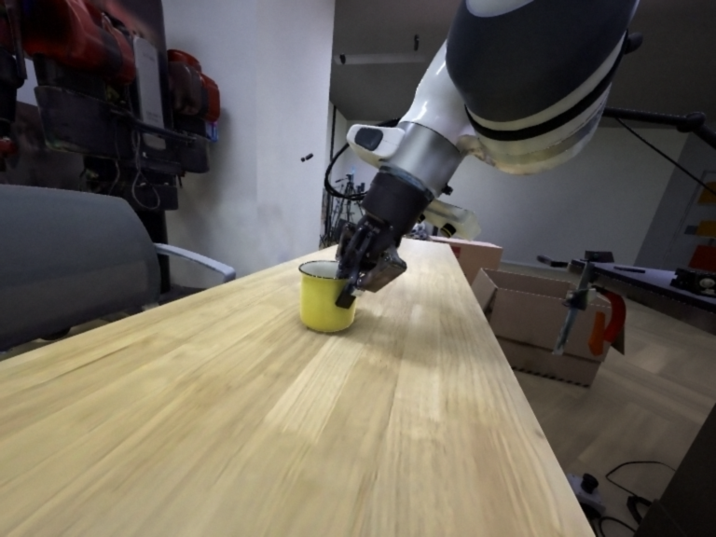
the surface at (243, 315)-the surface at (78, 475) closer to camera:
The surface at (78, 475).
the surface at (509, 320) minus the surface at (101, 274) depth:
73.9 centimetres.
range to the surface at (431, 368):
29.4 centimetres.
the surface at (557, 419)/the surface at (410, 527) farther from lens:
The surface at (557, 419).
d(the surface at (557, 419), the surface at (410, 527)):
144.5 centimetres.
